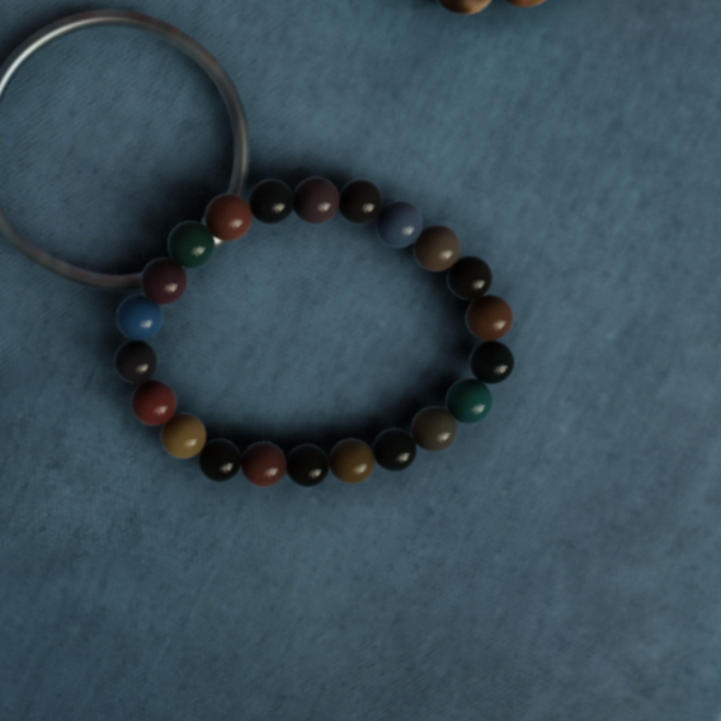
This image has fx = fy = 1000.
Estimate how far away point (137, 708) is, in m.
0.19
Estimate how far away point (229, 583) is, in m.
0.19
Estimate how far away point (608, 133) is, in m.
0.18
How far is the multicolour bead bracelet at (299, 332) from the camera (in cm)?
18.0
